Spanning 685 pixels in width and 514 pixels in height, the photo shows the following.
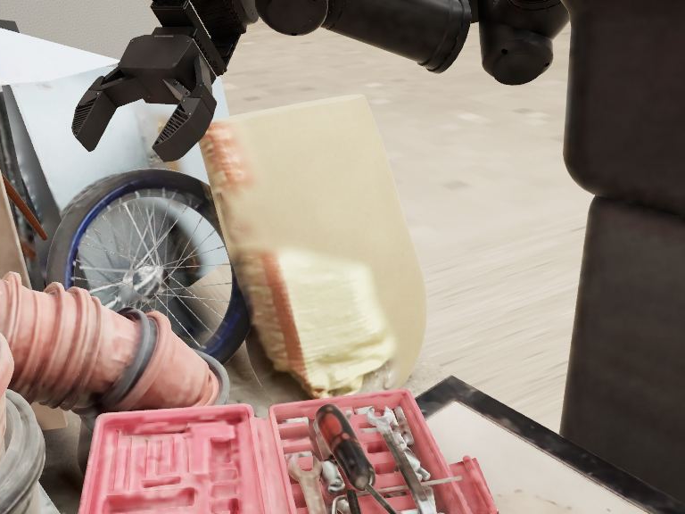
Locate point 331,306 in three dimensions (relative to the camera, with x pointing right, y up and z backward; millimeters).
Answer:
(-25, -106, -1509)

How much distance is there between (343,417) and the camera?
54.2cm

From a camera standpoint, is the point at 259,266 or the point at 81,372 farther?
the point at 259,266

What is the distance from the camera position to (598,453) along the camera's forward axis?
642 mm

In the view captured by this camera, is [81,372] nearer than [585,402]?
No

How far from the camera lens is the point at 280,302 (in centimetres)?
148.0

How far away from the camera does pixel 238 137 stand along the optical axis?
1.503 meters

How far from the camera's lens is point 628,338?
57.9cm

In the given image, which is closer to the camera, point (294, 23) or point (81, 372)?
point (294, 23)

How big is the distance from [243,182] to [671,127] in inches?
42.36

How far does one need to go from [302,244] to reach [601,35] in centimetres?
102.3

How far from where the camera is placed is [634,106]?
1.642 ft

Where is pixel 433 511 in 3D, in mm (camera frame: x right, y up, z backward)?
(59, -166, -462)

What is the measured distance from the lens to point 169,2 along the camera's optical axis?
2.261ft

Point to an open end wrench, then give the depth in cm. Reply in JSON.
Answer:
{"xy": [312, 478], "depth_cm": 50.2}

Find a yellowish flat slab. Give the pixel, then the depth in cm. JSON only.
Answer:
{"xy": [288, 178], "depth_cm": 149.7}

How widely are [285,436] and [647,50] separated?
38.2cm

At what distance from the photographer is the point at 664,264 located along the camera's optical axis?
53.6 cm

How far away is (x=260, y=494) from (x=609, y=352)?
31.0cm
